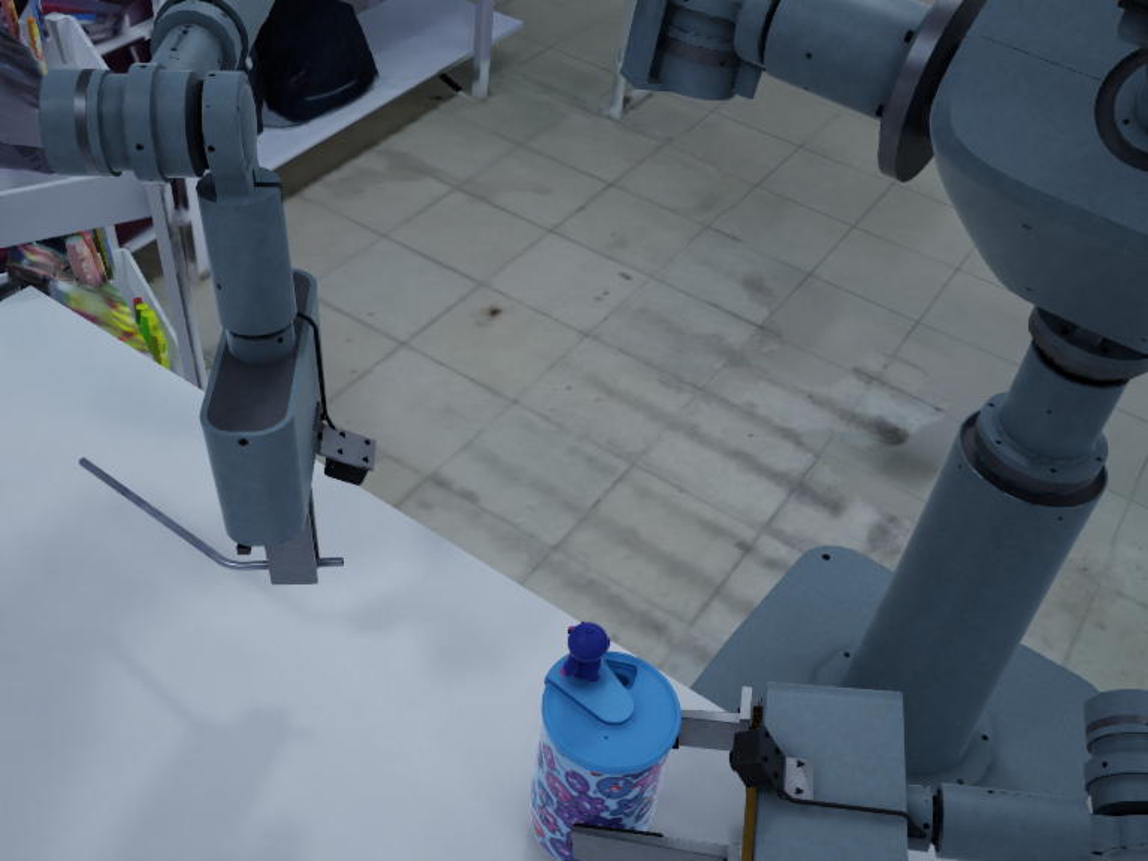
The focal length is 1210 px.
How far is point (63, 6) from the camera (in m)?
2.259
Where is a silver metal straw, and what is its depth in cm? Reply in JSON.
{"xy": [201, 543], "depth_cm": 79.9}
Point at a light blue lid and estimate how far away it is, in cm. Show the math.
Pixel: (622, 706)
Endpoints: (551, 668), (666, 754)
Apparent span = √((666 − 551)² + (754 − 668)²) = 144 px
Real span ≈ 8.1 cm
Depth = focal length × real span ÷ apparent span = 1210 × 8.1 ÷ 144 = 68.1 cm
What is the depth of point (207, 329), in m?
2.647
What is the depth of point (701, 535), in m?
2.350
